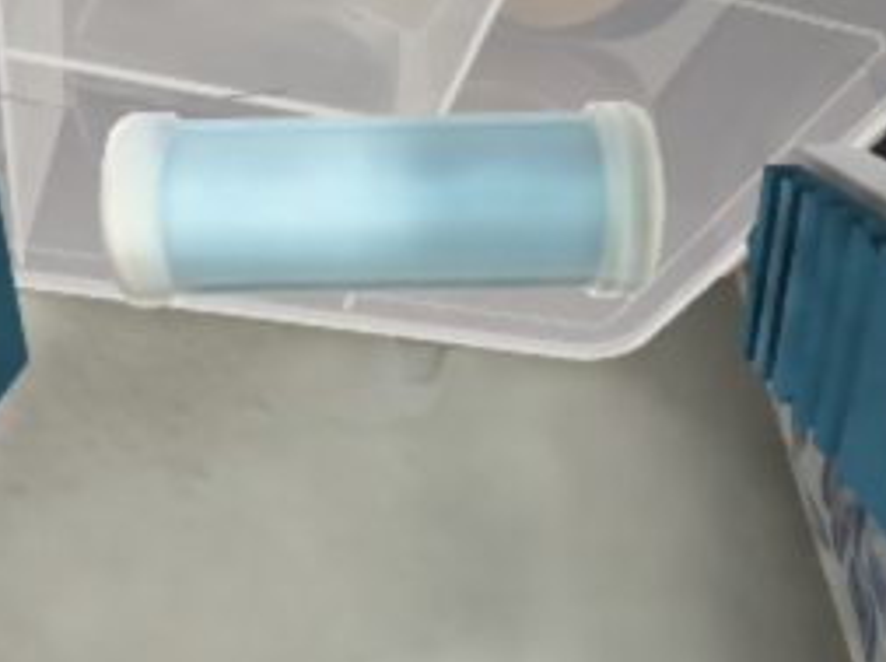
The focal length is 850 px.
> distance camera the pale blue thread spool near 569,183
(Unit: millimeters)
It's roughly 91 millimeters from the lens.
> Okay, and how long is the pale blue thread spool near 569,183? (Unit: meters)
Maybe 0.060 meters.
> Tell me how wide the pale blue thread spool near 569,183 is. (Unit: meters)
Around 0.020 meters across.
